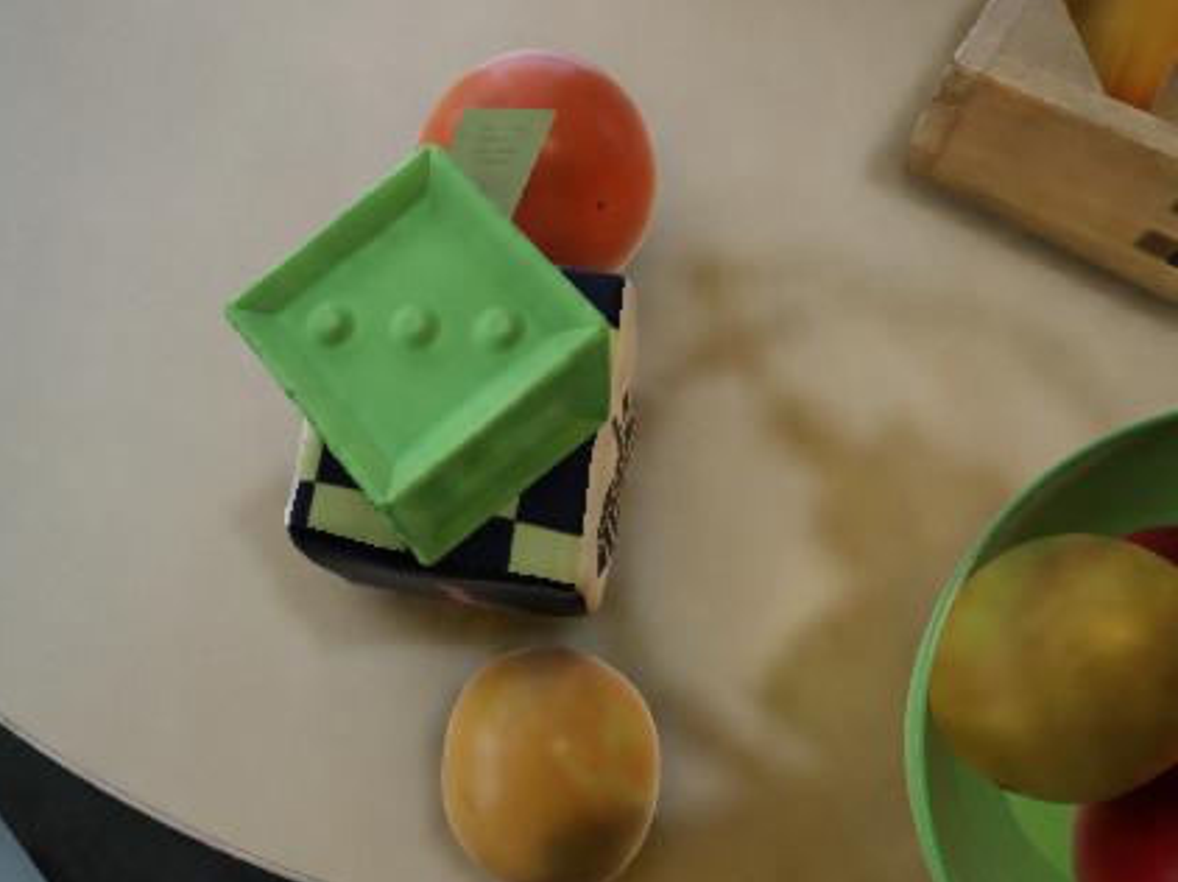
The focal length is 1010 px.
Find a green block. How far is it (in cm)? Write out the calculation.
Position in the image: (509, 389)
Endpoints: (321, 440), (546, 259)
Size in pixels = sqrt((546 - 321)^2 + (440 - 259)^2) = 289 px
True size: about 5.3 cm
Distance from the camera = focal length * true size / size in pixels = 1010 * 5.3 / 289 = 18.5 cm
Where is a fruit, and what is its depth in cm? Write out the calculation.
Position in the image: (537, 738)
Endpoints: (441, 771), (658, 771)
Size in pixels = 658 - 441 = 217 px
True size: about 5.5 cm
Distance from the camera = focal length * true size / size in pixels = 1010 * 5.5 / 217 = 25.6 cm
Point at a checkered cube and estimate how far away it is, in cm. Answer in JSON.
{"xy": [534, 537], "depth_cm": 22.9}
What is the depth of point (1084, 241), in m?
0.299
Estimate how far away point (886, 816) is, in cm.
27.7
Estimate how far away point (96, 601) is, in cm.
32.6
